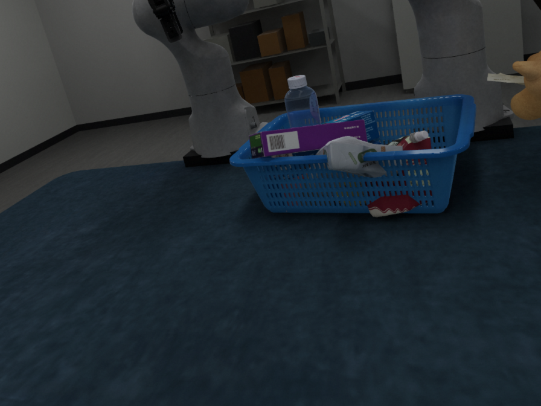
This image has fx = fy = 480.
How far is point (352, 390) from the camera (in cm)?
42.1
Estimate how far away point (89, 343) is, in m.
0.57
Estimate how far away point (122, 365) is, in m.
0.52
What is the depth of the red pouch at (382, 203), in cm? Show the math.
Physical size ≈ 6.4 cm
Edge pixels: (367, 206), (411, 198)
Apparent size = √((411 − 367)² + (206 − 198)²) = 45 px
Depth = focal length × physical size / apparent size = 480 × 6.4 / 45 = 68.3 cm
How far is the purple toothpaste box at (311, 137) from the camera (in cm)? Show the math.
Physical size ≈ 18.5 cm
Edge pixels: (250, 146), (365, 130)
Apparent size = √((365 − 250)² + (146 − 130)²) = 116 px
Depth = focal length × physical size / apparent size = 480 × 18.5 / 116 = 76.6 cm
